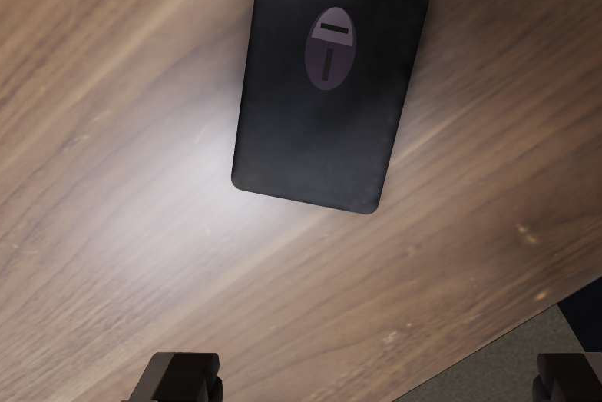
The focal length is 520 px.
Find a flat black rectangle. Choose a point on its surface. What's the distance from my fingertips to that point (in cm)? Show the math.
Where the fingertips would meet: at (377, 369), depth: about 13.0 cm
Flat black rectangle: at (302, 48), depth: about 20.6 cm
Ahead = object depth - fingertip depth = 20.6 - 13.0 = 7.6 cm
Right of the fingertips: about -2.7 cm
Down from the fingertips: about -10.0 cm
Total distance = sqrt(ahead^2 + right^2 + down^2) = sqrt(7.6^2 + (-2.7)^2 + (-10.0)^2) = 12.8 cm
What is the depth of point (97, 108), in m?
0.221
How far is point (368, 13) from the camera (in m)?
0.201
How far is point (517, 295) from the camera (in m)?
0.254
